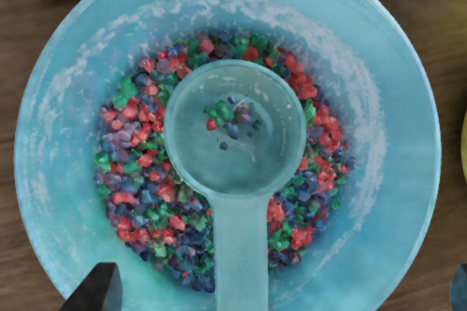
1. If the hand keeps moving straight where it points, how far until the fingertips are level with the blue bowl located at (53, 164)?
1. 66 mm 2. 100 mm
2
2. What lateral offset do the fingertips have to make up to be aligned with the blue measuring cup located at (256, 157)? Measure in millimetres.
left 3 mm
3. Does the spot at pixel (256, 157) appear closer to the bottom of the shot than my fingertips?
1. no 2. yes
1
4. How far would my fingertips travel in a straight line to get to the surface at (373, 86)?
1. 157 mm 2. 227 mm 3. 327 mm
1
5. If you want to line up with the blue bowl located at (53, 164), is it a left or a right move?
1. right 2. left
2
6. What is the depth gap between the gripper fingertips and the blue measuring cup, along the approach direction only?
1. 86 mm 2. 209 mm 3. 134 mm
3
